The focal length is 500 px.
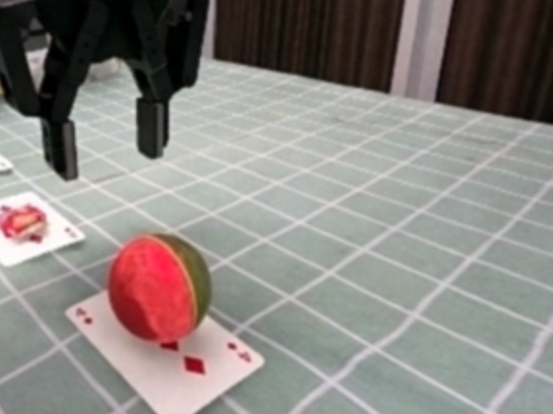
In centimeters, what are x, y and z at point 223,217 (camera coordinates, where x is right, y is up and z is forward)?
(-4.3, -0.6, 37.0)

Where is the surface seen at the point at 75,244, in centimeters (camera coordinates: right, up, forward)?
(-13.2, -2.5, 31.3)

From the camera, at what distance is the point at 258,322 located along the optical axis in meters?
0.27

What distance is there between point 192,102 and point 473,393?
45.6 cm

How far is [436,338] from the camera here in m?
0.29

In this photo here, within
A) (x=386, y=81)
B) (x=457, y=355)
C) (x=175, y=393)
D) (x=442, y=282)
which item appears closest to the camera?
(x=175, y=393)

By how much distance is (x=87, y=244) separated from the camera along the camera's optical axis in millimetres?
315

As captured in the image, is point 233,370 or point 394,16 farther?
point 394,16

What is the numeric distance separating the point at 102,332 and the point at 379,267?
17.0cm

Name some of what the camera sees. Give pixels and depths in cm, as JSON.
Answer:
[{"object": "playing card", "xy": [60, 234], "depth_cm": 31.1}]

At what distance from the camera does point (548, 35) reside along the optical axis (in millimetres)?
708

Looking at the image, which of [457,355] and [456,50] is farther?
[456,50]

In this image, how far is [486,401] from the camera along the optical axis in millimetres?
256

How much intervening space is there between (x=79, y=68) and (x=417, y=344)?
21.5 centimetres

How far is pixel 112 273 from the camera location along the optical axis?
0.23 m

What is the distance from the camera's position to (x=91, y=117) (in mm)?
542

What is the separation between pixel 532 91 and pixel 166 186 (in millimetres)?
539

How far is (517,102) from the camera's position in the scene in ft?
2.47
